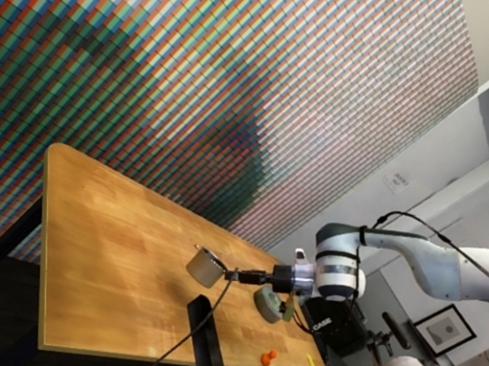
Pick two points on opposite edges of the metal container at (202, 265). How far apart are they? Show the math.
Real size ≈ 8.8 cm
Edge pixels: (194, 257), (218, 280)
Size in the image = √((218 - 194)² + (280 - 257)²) = 33 px
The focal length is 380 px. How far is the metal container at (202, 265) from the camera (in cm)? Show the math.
Distance from the camera = focal length × real size / size in the image = 380 × 8.8 / 33 = 101.3 cm
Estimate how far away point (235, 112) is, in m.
1.46
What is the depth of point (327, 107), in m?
1.61
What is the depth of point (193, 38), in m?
1.20
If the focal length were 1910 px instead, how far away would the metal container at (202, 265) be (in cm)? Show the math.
Distance from the camera = focal length × real size / size in the image = 1910 × 8.8 / 33 = 509.3 cm
